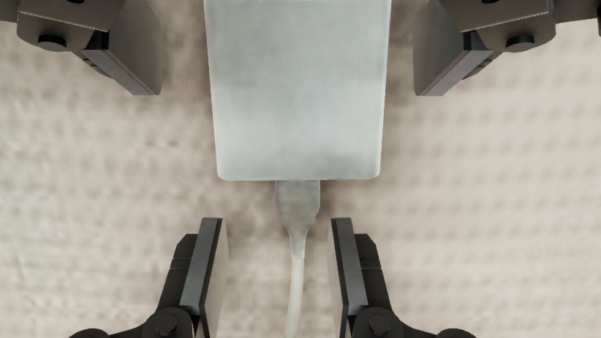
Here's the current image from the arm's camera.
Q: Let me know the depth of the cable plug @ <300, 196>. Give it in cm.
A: 14.6 centimeters or so.
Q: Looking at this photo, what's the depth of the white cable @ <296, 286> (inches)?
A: 6.1 inches or so.
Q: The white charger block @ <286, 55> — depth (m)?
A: About 0.119 meters.
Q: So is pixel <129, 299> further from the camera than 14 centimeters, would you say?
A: Yep.
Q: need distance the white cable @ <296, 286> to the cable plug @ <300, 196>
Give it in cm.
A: Best guess: 3.4 centimeters.
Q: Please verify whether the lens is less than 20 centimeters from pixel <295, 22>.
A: Yep.
